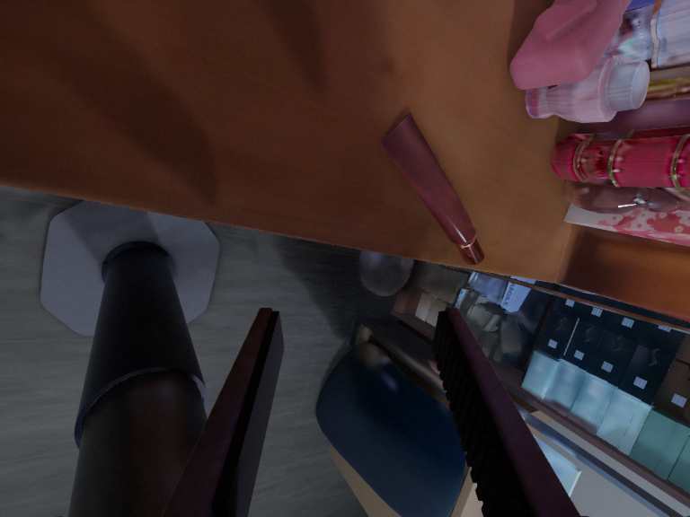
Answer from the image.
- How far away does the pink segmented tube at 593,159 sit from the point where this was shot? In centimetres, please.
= 25.9
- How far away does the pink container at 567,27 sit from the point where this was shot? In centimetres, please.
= 19.0
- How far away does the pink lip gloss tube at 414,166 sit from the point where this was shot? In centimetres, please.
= 19.0
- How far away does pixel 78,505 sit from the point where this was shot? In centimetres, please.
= 32.6
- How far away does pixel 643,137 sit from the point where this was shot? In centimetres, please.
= 24.0
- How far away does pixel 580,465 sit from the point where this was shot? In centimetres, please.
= 141.4
